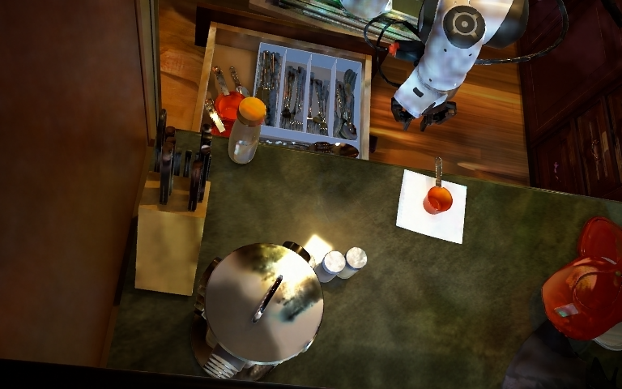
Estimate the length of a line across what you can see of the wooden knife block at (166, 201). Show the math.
Real size ≈ 10.5 cm
Edges: (140, 197), (206, 207)
Size in the image = sqrt((206 - 140)^2 + (207 - 197)^2) = 67 px
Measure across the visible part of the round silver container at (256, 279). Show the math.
Real size ≈ 15.8 cm
Edges: (204, 295), (314, 336)
Size in the image = sqrt((314 - 204)^2 + (336 - 295)^2) = 117 px
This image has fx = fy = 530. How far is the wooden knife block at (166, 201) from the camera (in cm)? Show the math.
Distance from the camera = focal length * real size / size in the image = 530 * 10.5 / 67 = 83.1 cm
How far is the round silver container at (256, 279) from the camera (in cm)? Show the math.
Distance from the camera = focal length * real size / size in the image = 530 * 15.8 / 117 = 71.6 cm
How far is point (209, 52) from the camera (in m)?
1.336
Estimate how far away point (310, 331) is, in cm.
71.1
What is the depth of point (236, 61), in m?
1.423
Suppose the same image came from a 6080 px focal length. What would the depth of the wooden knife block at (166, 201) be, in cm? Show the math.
Distance from the camera = focal length * real size / size in the image = 6080 * 10.5 / 67 = 952.8 cm
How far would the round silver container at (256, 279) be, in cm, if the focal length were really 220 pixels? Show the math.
Distance from the camera = focal length * real size / size in the image = 220 * 15.8 / 117 = 29.7 cm
